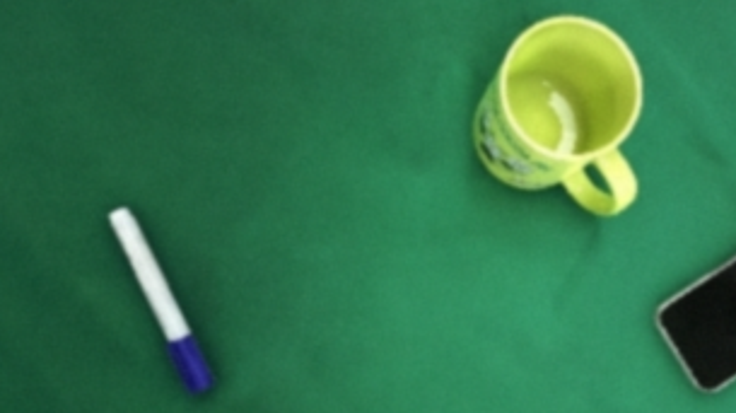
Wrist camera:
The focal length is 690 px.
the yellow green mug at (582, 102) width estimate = 8.8 centimetres.
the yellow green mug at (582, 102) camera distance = 48.9 centimetres.
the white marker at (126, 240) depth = 45.1 centimetres.
